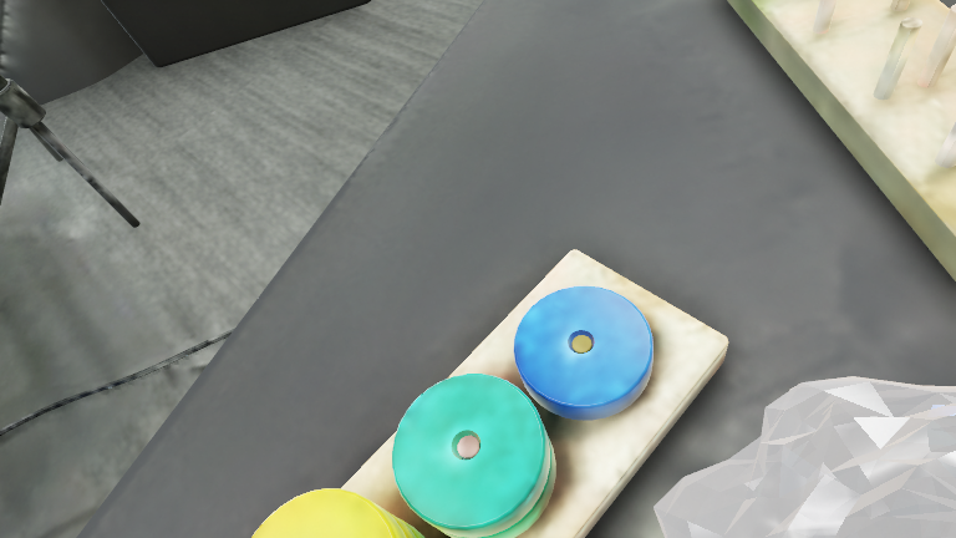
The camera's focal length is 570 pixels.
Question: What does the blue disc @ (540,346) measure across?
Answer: In reality, the blue disc @ (540,346) is 3.6 centimetres wide.

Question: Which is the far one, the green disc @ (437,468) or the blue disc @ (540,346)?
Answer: In terms of distance to the camera, between the green disc @ (437,468) and the blue disc @ (540,346) the larger belongs to the blue disc.

